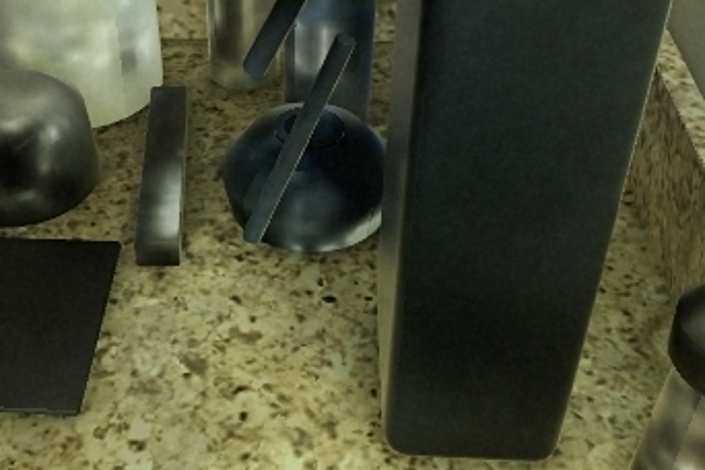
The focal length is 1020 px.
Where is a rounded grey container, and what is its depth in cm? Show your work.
Position in the image: (34, 130)
Endpoints: (2, 70), (28, 225)
Apparent size = √((28 − 2)² + (225 − 70)²) = 157 px
Actual size ≈ 11.9 cm
Depth = focal length × actual size ÷ apparent size = 1020 × 11.9 ÷ 157 = 77.3 cm
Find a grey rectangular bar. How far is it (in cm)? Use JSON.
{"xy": [165, 182], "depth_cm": 72.7}
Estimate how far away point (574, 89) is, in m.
0.404
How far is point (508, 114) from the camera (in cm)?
41.4
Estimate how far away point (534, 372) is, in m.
0.503
